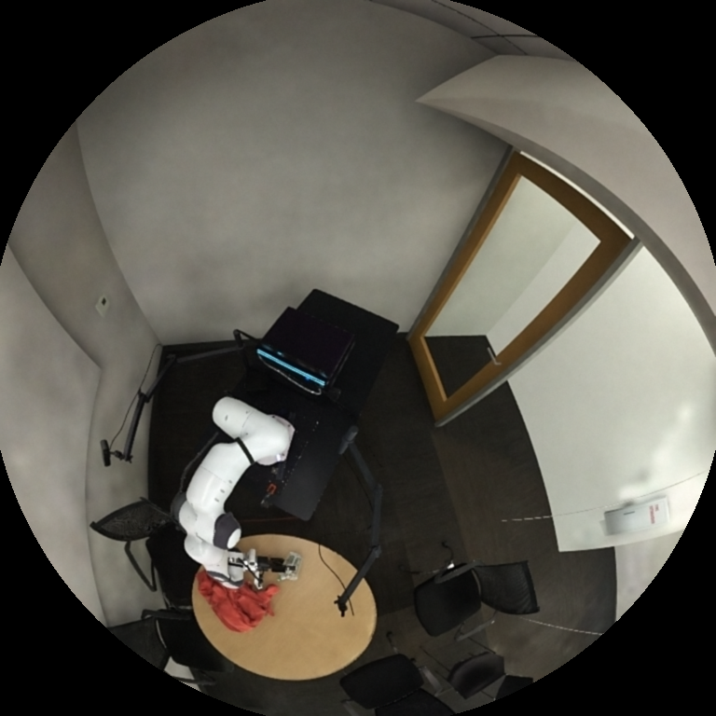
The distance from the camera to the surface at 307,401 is 1167 millimetres.
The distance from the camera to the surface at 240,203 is 1158 millimetres.
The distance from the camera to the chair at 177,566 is 847 millimetres.
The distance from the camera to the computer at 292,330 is 1174 millimetres.
